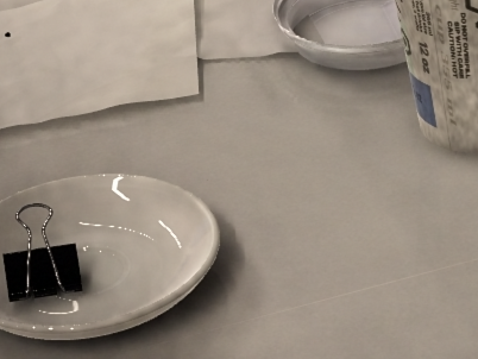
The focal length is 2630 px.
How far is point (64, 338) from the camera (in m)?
1.113
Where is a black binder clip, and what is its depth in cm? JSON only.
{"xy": [27, 263], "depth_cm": 114.8}
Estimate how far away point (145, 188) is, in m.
1.203
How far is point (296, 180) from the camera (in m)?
1.230
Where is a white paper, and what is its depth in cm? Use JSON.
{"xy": [142, 55], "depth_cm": 133.6}
